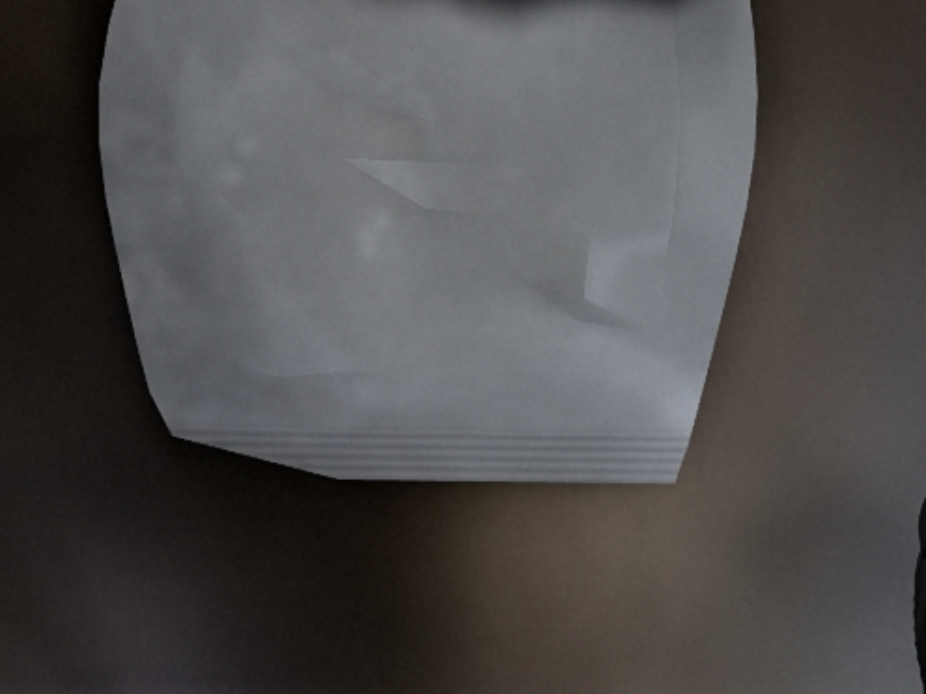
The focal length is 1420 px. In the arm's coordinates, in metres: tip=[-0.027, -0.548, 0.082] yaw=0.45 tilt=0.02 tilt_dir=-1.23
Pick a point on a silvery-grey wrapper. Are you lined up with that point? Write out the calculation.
Silvery-grey wrapper: pixel (531, 189)
Going straight down, the gripper lands at: (366, 309)
Gap right in the picture ~ 0.016 m
Gap up in the picture ~ 0.015 m
Picture right, in the arm's axes = (cos(yaw), sin(yaw)) = (cos(0.45), sin(0.45)) = (0.900, 0.435)
Picture up, in the arm's axes = (-sin(yaw), cos(yaw)) = (-0.435, 0.900)
Move = gap right * picture right + gap up * picture up = 0.016 * (0.900, 0.435) + 0.015 * (-0.435, 0.900) = (0.008, 0.020) m
New position = tip + move = (-0.027, -0.548) + (0.008, 0.020) = (-0.019, -0.528) m
Distance to move = sqrt(0.008**2 + 0.020**2) = 0.022 m
Lined up (within 0.02 m)? 0.022 >= 0.02, so no
